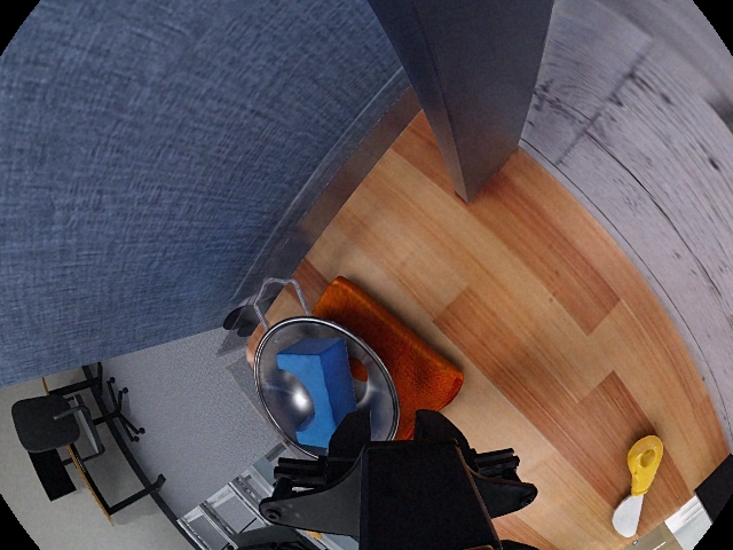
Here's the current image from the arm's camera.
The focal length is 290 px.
straight-line distance the toy knife at (646,454) to the blue block at (331,382) - 0.216 metres.
range pixel (383,258) to pixel (632,397) - 0.187 metres.
sensor-to-blue block at (331,382) distance - 0.147 metres.
measured depth of the toy knife at (646,454) - 0.103 metres.
camera-to-pixel (395,457) distance - 0.068 metres.
point-to-point distance pixel (591,306)–pixel (395,457) - 0.137 metres.
